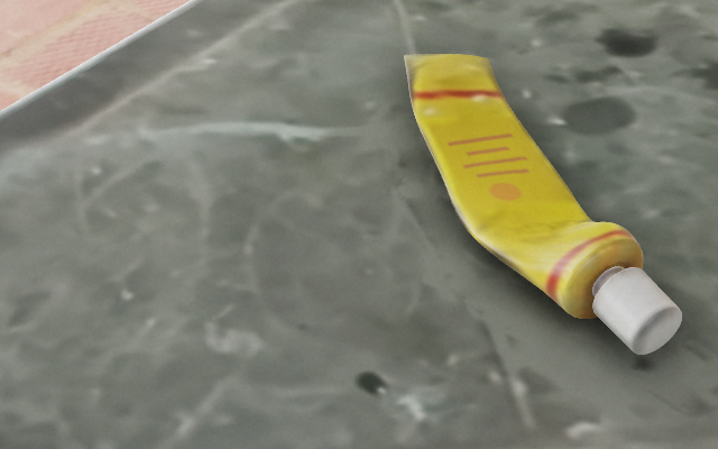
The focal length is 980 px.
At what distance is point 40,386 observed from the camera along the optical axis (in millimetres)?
178

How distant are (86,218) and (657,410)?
0.122 metres

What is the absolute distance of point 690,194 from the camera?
22.2cm

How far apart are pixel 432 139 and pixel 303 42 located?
0.057 meters

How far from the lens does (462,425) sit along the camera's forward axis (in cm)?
17.5

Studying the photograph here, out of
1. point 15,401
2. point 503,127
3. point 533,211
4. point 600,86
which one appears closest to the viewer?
point 15,401

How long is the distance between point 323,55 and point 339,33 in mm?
11

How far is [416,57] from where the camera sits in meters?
0.240

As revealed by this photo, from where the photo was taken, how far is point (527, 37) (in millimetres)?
264

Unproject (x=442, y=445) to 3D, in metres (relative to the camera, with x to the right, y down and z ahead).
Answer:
(0.015, 0.039, 0.172)

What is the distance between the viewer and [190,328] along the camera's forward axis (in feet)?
0.621

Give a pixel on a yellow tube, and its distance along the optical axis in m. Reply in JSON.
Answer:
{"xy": [453, 92], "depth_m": 0.232}

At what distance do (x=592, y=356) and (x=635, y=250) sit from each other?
0.022 meters

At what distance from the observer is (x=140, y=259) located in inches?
7.93

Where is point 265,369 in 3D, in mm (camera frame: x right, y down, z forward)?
(-17, 27, 183)

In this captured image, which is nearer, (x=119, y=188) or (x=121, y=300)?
(x=121, y=300)

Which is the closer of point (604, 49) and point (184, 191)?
point (184, 191)

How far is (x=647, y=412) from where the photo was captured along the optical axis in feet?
0.586
